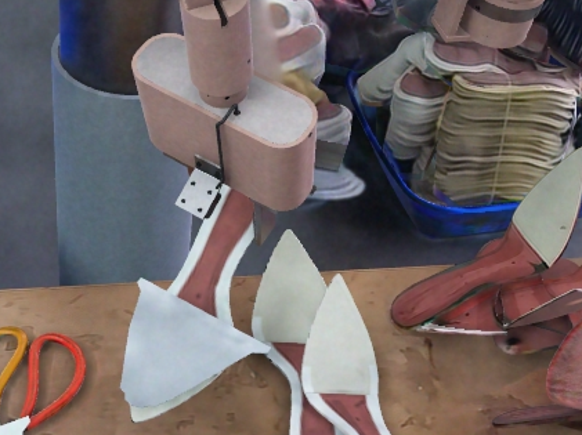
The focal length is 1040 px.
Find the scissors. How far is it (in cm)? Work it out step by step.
Pixel: (67, 398)
Opposite edges: (29, 382), (80, 389)
Span in the image = sqrt((80 - 29)^2 + (389 - 382)^2) = 51 px
Real span: about 4.6 cm
Distance from the camera = focal length * real span / span in the image = 1040 * 4.6 / 51 = 93.8 cm
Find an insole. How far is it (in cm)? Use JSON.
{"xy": [340, 369], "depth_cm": 98.5}
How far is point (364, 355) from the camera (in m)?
1.001
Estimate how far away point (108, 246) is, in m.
1.307
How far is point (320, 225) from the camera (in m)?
2.208
